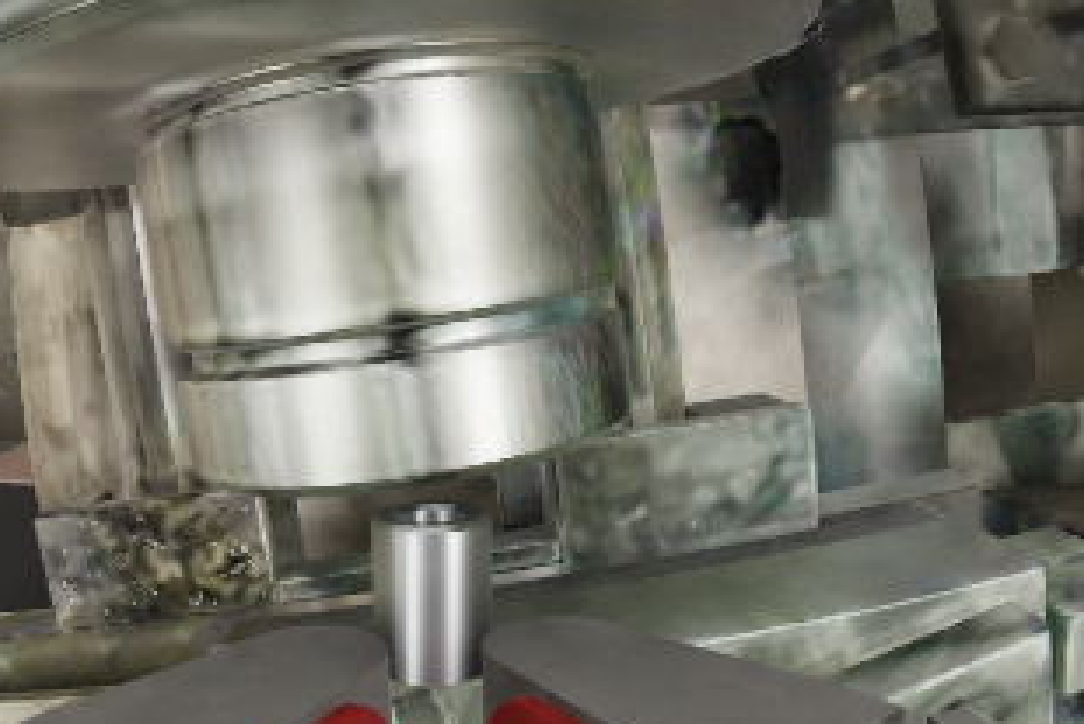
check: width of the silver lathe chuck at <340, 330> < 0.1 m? Yep
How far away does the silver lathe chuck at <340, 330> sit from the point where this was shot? Approximately 0.122 m
